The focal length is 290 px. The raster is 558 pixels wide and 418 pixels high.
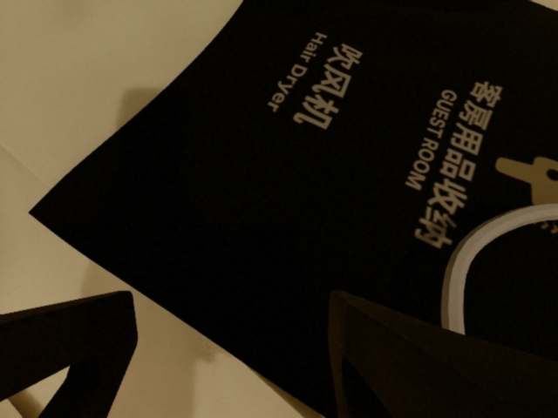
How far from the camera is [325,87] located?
0.508 feet

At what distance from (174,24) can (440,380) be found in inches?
8.56

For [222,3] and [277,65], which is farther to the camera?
[222,3]

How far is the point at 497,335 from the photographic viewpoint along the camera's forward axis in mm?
103

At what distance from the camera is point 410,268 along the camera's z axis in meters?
0.113

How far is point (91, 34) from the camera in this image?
0.179m

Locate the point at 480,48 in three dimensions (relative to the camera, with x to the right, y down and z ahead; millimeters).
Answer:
(112, -89, 162)

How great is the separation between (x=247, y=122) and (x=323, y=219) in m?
0.063

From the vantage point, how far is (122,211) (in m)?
0.125

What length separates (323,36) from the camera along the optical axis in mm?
169

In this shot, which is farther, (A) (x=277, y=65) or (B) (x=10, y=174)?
(B) (x=10, y=174)

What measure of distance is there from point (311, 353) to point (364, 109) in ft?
0.377

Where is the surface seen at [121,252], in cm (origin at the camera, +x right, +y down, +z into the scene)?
(-6.4, 1.8, 11.9)

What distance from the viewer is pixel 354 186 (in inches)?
5.10

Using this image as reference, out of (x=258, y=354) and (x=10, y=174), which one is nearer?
(x=258, y=354)

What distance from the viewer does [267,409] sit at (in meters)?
0.170

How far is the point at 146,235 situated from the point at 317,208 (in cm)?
7.2
